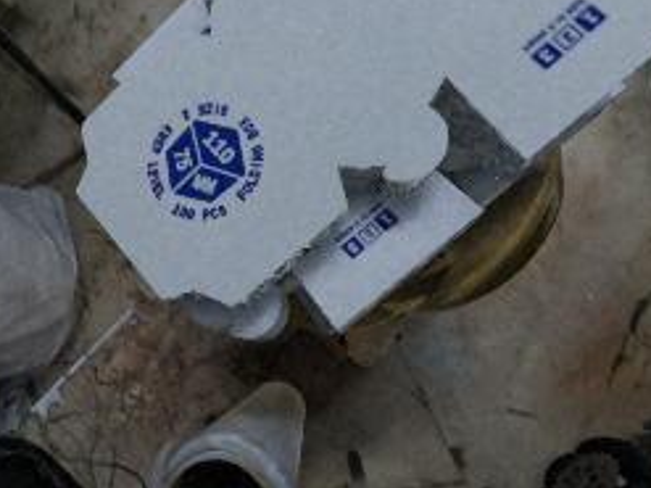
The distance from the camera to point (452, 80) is 11 inches.
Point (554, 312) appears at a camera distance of 33 inches.
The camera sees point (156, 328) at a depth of 31 inches.
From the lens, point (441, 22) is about 11 inches away.
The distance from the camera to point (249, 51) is 11 inches.
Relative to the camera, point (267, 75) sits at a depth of 11 inches.
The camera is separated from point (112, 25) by 38 inches.
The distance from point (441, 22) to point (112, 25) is 38 inches.
